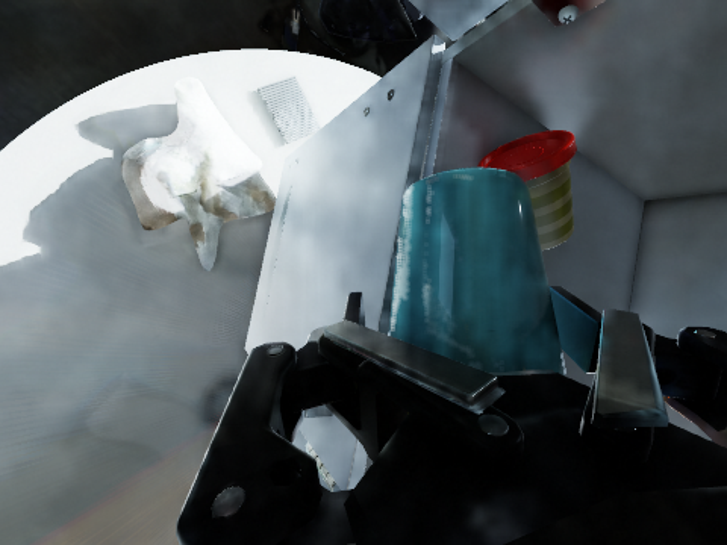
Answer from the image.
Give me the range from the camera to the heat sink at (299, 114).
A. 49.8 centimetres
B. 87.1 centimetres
A. 49.8 centimetres

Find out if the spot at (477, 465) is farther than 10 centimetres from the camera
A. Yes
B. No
B. No

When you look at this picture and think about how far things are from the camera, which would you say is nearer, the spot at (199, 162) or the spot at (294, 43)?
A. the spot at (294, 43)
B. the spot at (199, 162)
B. the spot at (199, 162)

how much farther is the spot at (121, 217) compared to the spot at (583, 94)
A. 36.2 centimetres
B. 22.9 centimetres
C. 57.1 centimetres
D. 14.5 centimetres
B. 22.9 centimetres

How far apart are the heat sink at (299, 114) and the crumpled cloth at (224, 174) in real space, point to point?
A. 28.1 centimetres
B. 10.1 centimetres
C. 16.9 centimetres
C. 16.9 centimetres

